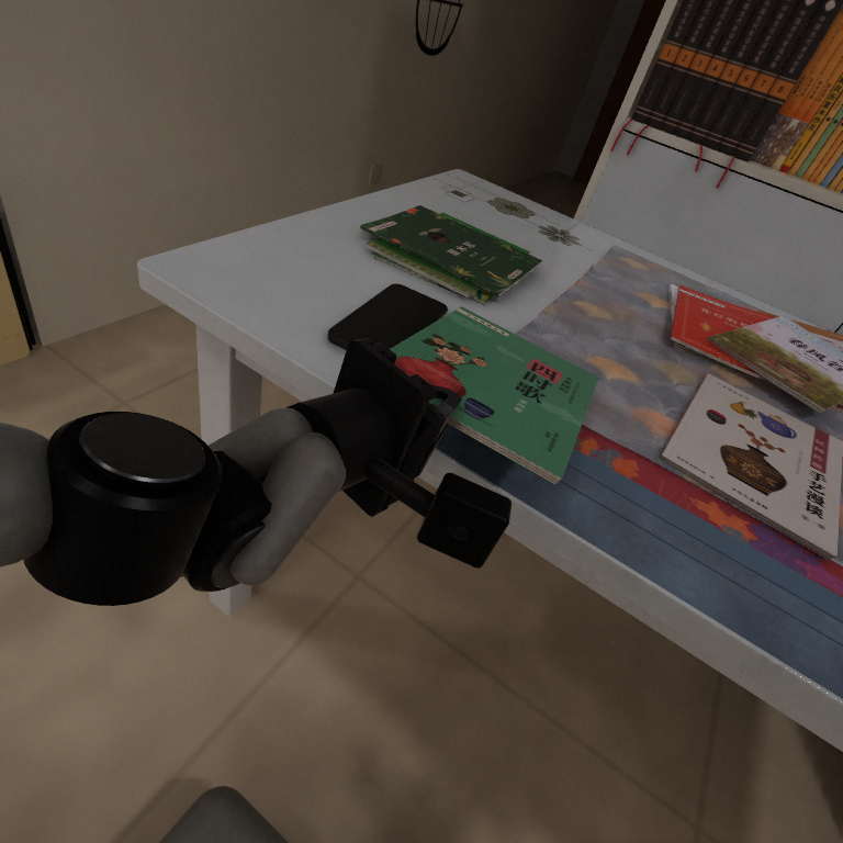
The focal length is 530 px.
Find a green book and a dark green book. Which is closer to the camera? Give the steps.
Green book: at (515, 388), depth: about 46.4 cm
Dark green book: at (472, 247), depth: about 80.0 cm
Depths: 46.4 < 80.0
Closer to the camera: green book
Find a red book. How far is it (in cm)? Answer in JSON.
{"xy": [690, 328], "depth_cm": 76.3}
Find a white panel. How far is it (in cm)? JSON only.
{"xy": [741, 255], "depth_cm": 96.4}
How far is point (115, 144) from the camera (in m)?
1.391
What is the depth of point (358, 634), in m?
1.097
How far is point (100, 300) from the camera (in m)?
1.585
